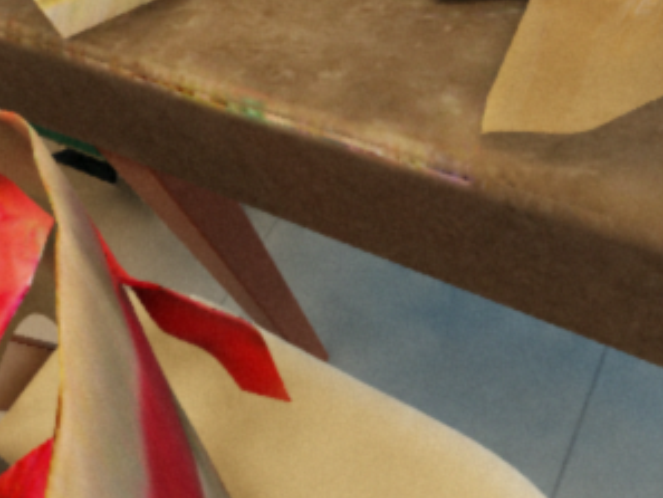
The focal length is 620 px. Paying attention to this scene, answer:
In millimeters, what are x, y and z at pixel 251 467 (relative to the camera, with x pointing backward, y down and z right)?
(-430, 148, -54)

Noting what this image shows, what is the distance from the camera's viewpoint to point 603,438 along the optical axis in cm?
80.7

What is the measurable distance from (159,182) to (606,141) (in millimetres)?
405

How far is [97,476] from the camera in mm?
114

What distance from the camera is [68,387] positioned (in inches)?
4.46

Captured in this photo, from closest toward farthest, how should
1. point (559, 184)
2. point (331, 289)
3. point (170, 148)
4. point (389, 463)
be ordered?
point (559, 184) < point (170, 148) < point (389, 463) < point (331, 289)

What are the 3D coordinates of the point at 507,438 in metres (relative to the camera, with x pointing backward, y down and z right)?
(-0.838, 0.255, 0.239)

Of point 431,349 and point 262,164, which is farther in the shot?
point 431,349

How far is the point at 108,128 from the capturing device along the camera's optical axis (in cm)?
28.5

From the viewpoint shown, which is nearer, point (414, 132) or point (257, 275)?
point (414, 132)

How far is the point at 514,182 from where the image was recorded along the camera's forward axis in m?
0.162

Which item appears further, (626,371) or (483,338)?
(483,338)

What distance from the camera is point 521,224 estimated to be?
0.171 meters

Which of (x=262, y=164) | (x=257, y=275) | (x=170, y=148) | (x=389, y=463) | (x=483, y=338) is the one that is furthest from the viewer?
(x=483, y=338)

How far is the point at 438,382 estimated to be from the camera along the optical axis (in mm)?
899

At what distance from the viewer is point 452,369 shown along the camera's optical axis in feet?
2.963

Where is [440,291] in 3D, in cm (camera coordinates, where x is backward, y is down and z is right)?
(-96.8, 6.6, 17.4)

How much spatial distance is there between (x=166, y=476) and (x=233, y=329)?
0.071m

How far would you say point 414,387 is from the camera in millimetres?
905

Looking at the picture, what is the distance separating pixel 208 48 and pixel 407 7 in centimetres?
7.1

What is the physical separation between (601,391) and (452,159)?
0.777m

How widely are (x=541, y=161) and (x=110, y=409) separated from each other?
0.389 ft

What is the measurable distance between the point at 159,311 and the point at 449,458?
263 millimetres
